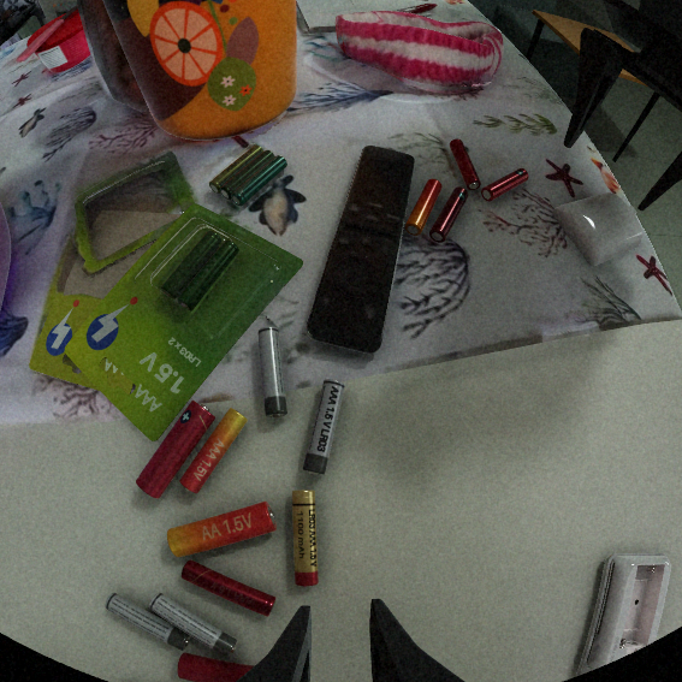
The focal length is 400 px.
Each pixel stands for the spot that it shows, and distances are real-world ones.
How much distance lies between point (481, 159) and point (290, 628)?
291 mm

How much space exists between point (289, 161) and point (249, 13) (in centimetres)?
10.4

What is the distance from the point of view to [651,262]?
228 millimetres

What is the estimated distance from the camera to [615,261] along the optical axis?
8.87 inches

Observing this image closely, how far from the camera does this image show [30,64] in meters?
0.36

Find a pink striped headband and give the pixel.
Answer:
(423, 61)

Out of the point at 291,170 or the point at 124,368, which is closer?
the point at 124,368

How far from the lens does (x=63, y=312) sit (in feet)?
0.66

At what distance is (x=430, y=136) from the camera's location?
0.26 meters

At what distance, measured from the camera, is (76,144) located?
0.26 m

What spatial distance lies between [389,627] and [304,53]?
1.376 feet

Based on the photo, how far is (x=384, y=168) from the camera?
0.766 ft

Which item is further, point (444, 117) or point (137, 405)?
point (444, 117)

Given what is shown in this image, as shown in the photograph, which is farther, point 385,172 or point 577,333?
point 385,172

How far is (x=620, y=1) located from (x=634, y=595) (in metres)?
0.32

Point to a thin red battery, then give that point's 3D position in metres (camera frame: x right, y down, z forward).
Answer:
[219, 582], at (-0.052, 0.104, 0.144)

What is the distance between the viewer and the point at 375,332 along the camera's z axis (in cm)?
19.1

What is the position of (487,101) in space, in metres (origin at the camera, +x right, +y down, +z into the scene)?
(0.128, -0.209, 0.287)

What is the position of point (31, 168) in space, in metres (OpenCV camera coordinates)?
(-0.275, -0.156, 0.256)

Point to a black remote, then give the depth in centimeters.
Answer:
(356, 322), 19.2 centimeters
